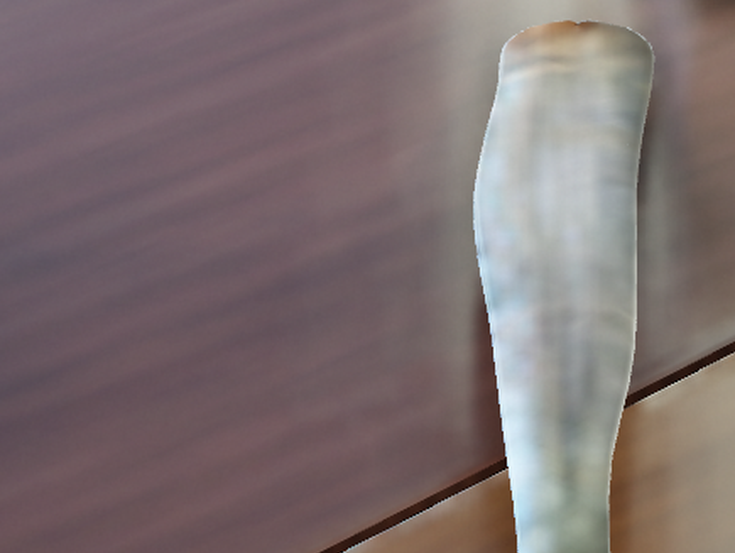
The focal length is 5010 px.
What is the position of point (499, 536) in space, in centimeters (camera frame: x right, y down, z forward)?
(1.1, 2.2, 42.5)

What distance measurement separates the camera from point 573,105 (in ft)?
1.60

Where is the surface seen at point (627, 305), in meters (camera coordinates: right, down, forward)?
(0.023, 0.002, 0.436)

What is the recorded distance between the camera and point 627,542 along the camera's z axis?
424 millimetres

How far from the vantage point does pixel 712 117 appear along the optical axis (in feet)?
1.63

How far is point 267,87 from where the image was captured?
505 mm

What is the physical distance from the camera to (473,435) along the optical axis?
441mm

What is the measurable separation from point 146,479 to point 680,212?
2.76 inches

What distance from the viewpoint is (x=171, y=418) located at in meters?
0.44

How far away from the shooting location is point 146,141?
1.622 feet

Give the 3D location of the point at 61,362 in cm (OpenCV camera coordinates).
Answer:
(-2.8, 0.8, 45.4)

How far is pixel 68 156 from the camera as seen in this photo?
1.613 ft

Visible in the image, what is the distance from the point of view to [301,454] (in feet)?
1.44
